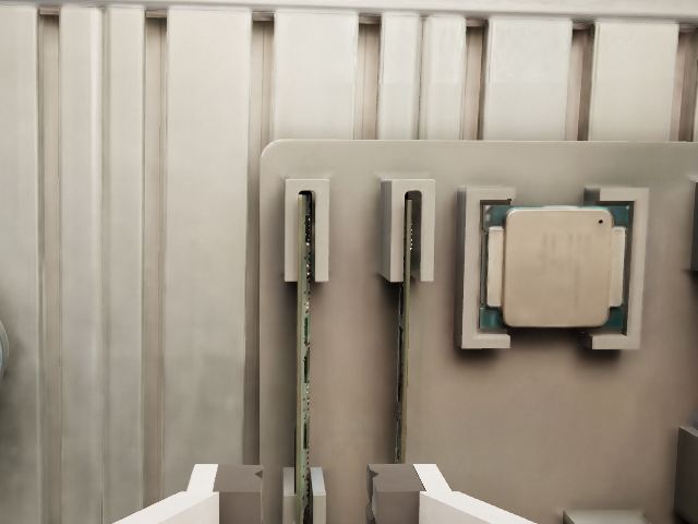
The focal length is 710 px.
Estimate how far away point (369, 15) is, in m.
0.26
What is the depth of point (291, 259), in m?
0.24
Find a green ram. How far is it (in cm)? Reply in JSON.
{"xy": [300, 465], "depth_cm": 24.2}
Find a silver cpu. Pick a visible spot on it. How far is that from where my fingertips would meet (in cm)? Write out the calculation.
Where the fingertips would meet: at (314, 494), depth ≈ 15.6 cm
Silver cpu: at (572, 274), depth ≈ 25.2 cm
Ahead = object depth - fingertip depth = 25.2 - 15.6 = 9.6 cm
Right of the fingertips ≈ 9.7 cm
Down from the fingertips ≈ -4.7 cm
Total distance = sqrt(ahead^2 + right^2 + down^2) = sqrt(9.6^2 + 9.7^2 + (-4.7)^2) = 14.4 cm
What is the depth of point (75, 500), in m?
0.28
